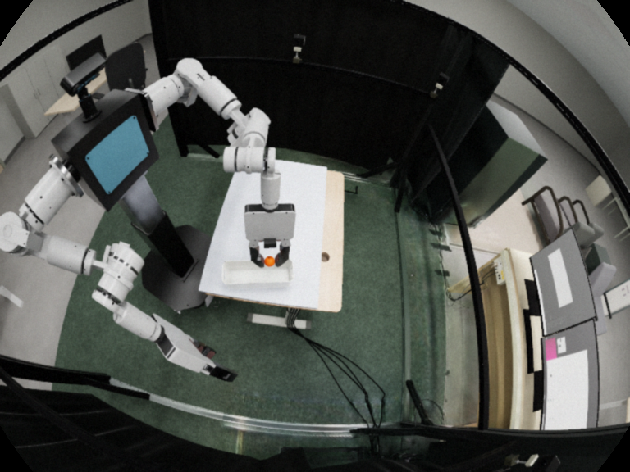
**Estimate the extra distance from the camera to pixel (324, 329) compared with pixel (215, 93). Use metres.**
0.878 m

**Estimate the extra distance from the camera to pixel (315, 265) compared with pixel (60, 187). Use metres.**
0.662 m

**Estimate the extra distance from the camera to pixel (411, 233) compared with pixel (300, 234). Use metres.**
0.975 m

**What's the range from the camera to pixel (411, 462) in metres?**
1.118 m

